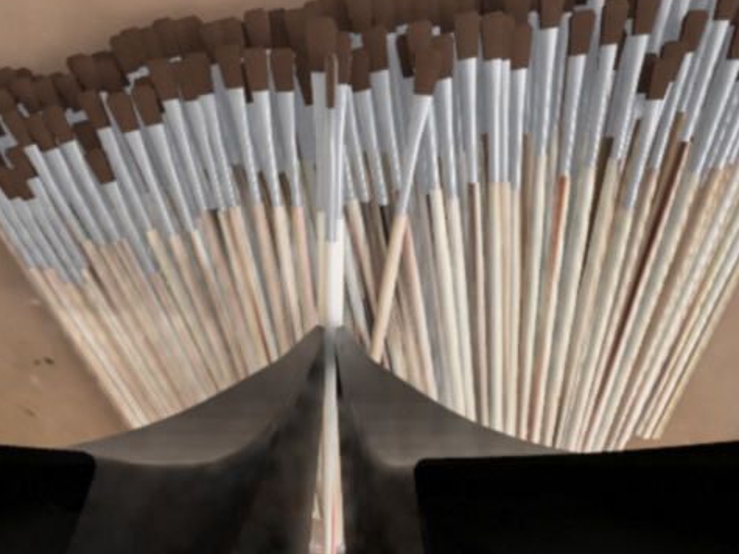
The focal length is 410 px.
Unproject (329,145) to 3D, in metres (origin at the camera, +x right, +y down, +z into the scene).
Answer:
(-0.009, -0.029, 0.087)

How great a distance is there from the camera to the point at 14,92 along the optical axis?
0.110m

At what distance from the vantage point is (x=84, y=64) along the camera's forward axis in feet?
0.354

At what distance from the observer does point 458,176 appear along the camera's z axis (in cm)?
12.2

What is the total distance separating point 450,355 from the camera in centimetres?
13.9

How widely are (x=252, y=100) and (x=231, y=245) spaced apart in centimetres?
4.2

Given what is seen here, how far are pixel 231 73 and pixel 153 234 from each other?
5.4 cm

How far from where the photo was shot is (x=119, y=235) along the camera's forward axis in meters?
0.123

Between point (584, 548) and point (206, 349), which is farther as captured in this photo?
point (206, 349)

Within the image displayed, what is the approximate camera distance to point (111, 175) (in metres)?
0.114

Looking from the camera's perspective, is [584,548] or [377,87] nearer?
[584,548]

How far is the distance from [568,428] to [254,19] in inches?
7.04

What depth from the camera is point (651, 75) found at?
0.112 metres

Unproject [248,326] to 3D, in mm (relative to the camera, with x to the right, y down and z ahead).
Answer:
(-41, 16, 137)

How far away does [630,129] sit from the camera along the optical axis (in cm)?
12.1

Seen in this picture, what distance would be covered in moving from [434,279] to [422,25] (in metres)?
0.069

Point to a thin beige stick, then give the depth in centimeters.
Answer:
(330, 329), 11.2 centimeters

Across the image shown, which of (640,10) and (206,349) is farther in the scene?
(206,349)
